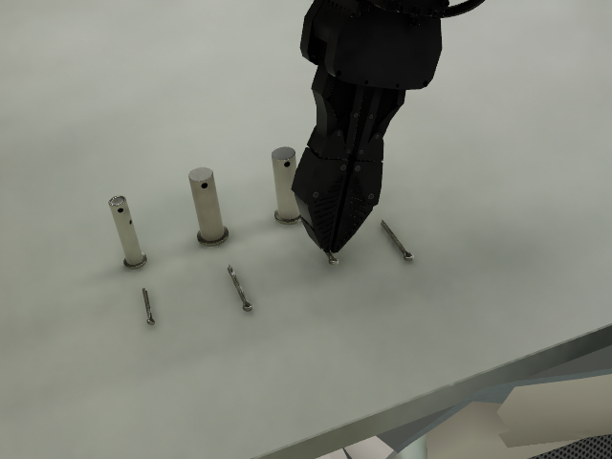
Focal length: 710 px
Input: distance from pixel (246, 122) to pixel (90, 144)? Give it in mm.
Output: About 159 mm apart.
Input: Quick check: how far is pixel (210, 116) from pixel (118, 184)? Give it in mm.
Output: It comes to 136 mm.
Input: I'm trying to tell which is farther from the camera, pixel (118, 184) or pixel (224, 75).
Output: My answer is pixel (224, 75).
